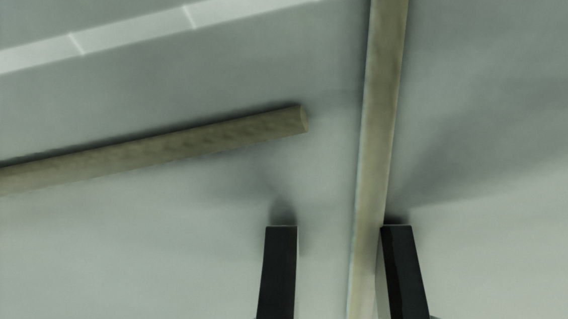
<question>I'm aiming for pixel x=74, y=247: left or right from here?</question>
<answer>left</answer>
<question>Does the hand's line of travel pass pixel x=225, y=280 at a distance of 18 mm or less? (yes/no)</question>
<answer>no</answer>
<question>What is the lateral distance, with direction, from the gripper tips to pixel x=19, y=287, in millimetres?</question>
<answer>left: 85 mm</answer>
